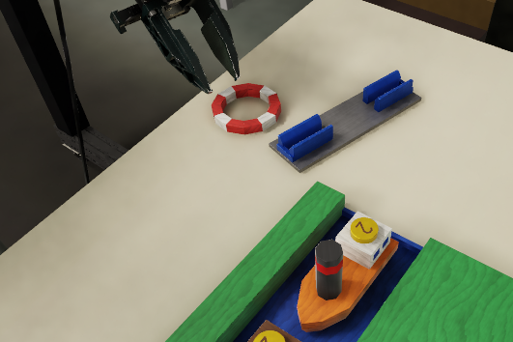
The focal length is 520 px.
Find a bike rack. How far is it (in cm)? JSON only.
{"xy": [304, 148], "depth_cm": 44.6}
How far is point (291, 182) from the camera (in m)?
0.440
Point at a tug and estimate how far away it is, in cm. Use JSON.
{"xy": [325, 304], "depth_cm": 34.0}
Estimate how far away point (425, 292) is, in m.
0.344
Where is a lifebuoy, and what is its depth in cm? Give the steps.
Pixel: (227, 97)
Edges: (213, 115), (279, 102)
Size in the image = √((279 - 213)² + (115 - 102)²) = 67 px
Actual size ≈ 6.2 cm
Distance from the camera = focal length × actual size / size in the image = 520 × 6.2 / 67 = 48.1 cm
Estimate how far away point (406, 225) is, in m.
0.411
